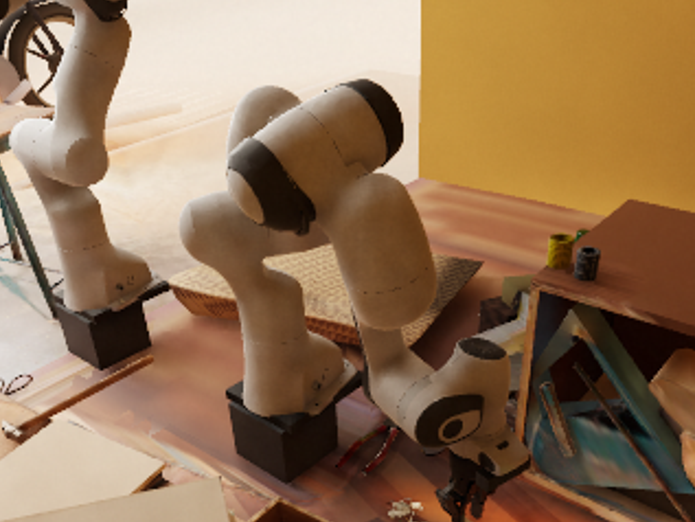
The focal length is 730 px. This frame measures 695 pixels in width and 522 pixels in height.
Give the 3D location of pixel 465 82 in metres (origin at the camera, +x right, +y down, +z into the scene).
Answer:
(0.389, -0.561, 2.546)

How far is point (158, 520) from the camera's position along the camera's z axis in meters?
0.762

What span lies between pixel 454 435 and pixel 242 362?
0.790m

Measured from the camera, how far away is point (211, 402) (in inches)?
60.36

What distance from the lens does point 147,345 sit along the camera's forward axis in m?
1.750

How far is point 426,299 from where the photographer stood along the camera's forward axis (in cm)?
86.6

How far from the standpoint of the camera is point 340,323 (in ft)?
5.386

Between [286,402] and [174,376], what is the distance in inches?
18.74

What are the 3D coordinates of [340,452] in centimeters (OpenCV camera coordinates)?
(-1.5, 37.8, 137.0)

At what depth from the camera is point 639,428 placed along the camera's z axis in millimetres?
1095

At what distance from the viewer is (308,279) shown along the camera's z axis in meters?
1.955

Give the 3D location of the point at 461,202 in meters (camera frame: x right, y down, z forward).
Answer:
(0.383, -0.172, 2.537)

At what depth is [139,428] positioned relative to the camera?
1459mm

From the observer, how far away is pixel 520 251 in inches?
85.16
